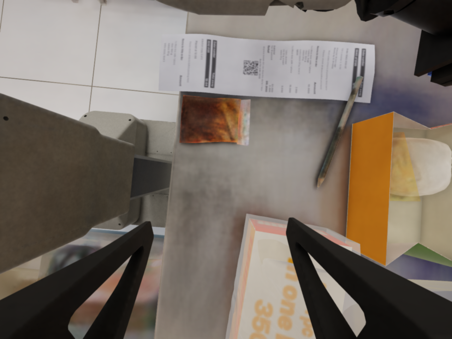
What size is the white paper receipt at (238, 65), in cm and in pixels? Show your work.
Physical span ≈ 29.8 cm
Edges: (159, 61), (374, 73)
Apparent span = √((374 − 159)² + (73 − 61)²) = 215 px
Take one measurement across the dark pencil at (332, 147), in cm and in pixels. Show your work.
Physical span ≈ 16.6 cm
Edges: (316, 189), (360, 75)
Apparent span = √((360 − 316)² + (189 − 75)²) = 122 px
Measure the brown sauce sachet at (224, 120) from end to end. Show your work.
Physical span ≈ 9.5 cm
Edges: (180, 118), (249, 122)
Apparent span = √((249 − 180)² + (122 − 118)²) = 69 px
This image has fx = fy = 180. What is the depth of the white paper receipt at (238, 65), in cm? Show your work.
Distance from the camera = focal length × physical span / apparent span = 180 × 29.8 / 215 = 24.9 cm
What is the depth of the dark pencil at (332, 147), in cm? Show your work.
Distance from the camera = focal length × physical span / apparent span = 180 × 16.6 / 122 = 24.5 cm
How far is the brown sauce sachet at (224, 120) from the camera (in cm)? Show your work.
Distance from the camera = focal length × physical span / apparent span = 180 × 9.5 / 69 = 24.8 cm
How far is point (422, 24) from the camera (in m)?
0.148
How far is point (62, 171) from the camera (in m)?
0.237
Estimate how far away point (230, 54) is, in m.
0.249
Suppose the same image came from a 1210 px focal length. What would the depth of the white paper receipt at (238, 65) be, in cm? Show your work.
Distance from the camera = focal length × physical span / apparent span = 1210 × 29.8 / 215 = 167.7 cm
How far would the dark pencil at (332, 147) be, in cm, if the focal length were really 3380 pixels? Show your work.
Distance from the camera = focal length × physical span / apparent span = 3380 × 16.6 / 122 = 459.9 cm
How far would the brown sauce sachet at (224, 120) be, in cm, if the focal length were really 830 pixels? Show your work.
Distance from the camera = focal length × physical span / apparent span = 830 × 9.5 / 69 = 114.3 cm
